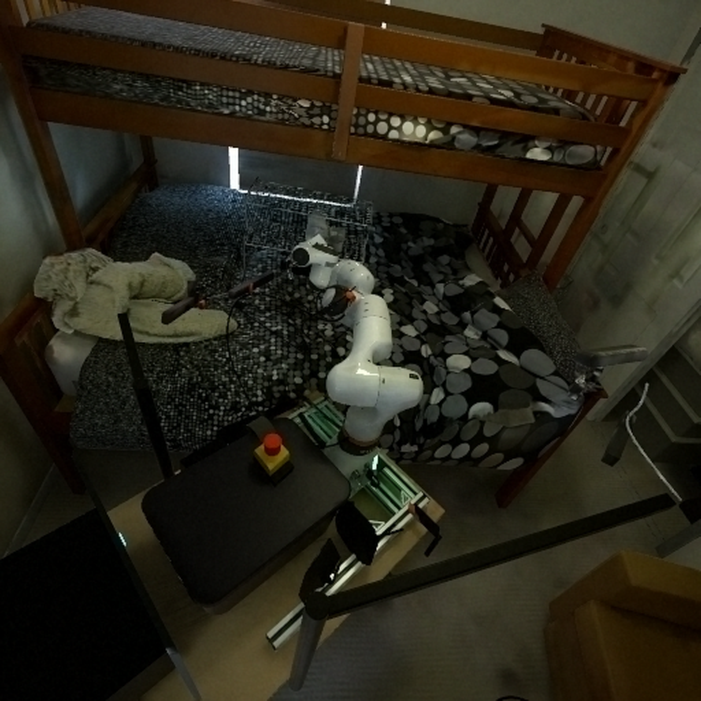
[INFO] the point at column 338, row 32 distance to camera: 4.1 ft
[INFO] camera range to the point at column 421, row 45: 4.2 ft
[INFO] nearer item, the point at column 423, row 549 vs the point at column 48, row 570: the point at column 48, row 570
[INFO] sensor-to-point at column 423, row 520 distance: 3.9 ft
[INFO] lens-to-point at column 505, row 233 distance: 8.0 ft
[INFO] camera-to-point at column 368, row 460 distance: 4.0 ft
